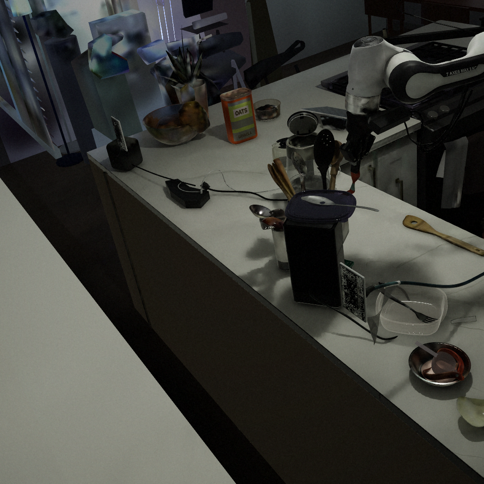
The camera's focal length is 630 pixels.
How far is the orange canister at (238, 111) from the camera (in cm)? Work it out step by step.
True span ≈ 22.2 cm
Opposite edges: (234, 89), (244, 141)
Apparent span = √((244 - 234)² + (141 - 89)²) = 53 px
Depth = focal length × true span / apparent span = 630 × 22.2 / 53 = 263.9 cm
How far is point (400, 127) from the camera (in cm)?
259.2
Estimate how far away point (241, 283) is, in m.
1.886
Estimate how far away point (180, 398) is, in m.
2.766
